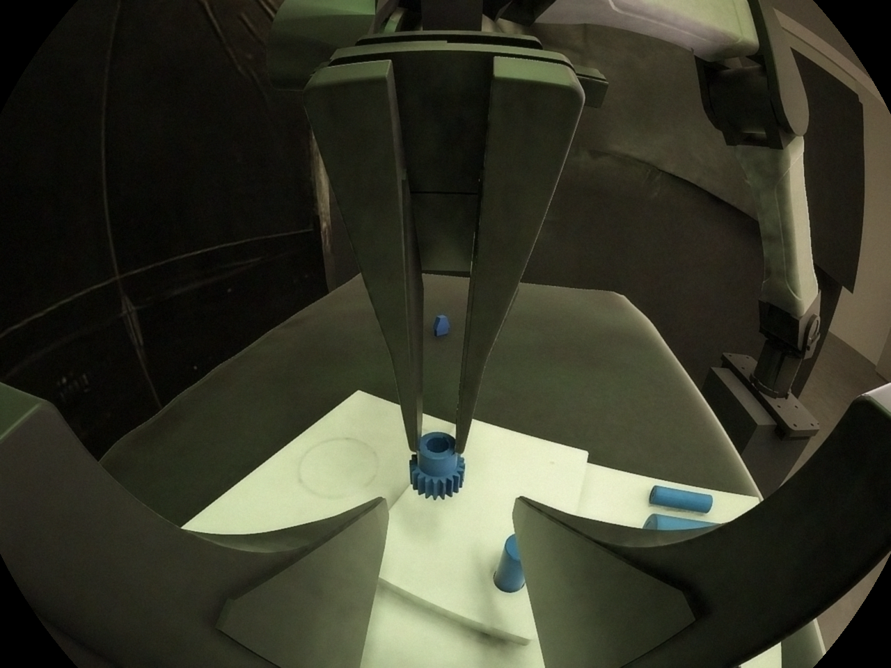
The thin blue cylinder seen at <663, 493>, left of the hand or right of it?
It's right for the thin blue cylinder seen at <663, 493>.
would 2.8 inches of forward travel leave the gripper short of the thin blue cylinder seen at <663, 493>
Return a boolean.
False
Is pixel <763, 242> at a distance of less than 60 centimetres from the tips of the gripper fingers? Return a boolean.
True
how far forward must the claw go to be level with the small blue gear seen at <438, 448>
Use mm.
Close to 24 millimetres.
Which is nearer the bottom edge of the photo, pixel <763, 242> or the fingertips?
The fingertips are nearer the bottom of the photo than pixel <763, 242>.
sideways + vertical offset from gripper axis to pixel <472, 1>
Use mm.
The in-plane displacement from the gripper axis to pixel <472, 1> amounts to 7 millimetres to the right and 169 millimetres up.
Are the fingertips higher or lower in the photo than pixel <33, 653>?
In the photo, the fingertips appear higher than pixel <33, 653>.
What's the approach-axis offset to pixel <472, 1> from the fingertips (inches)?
It's 1.3 inches.
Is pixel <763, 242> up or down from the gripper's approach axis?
To aim directly at pixel <763, 242>, the end effector must shift, in its own frame, up.
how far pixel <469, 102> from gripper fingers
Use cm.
About 12.6 centimetres from pixel <469, 102>.
